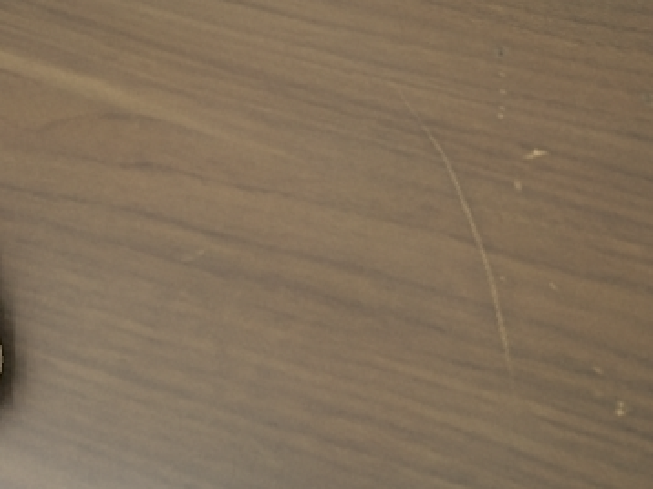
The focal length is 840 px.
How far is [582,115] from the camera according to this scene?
0.247 meters

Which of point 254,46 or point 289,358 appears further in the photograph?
point 254,46

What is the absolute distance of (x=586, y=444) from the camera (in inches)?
8.10

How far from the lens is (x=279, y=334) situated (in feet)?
0.717

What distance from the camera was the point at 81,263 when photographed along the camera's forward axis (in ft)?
0.749

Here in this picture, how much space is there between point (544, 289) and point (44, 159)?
0.145 meters

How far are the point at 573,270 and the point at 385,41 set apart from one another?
9.2 cm

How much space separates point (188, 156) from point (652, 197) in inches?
5.15

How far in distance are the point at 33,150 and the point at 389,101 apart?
106mm

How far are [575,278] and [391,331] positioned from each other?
0.167ft

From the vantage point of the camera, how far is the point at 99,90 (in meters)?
0.254

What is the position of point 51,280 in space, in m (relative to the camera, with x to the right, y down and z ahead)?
(-0.074, 0.009, 0.226)

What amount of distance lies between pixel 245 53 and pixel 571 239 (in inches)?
4.43

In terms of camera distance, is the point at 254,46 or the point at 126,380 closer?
the point at 126,380

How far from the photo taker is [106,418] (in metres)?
0.210

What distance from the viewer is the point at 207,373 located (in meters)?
0.215

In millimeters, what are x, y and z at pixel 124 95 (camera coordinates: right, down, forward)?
(-61, -45, 253)

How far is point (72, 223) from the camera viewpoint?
0.234 metres

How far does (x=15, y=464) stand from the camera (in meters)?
0.205

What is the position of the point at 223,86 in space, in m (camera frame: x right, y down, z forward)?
(-0.031, -0.048, 0.253)

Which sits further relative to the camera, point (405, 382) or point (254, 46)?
point (254, 46)
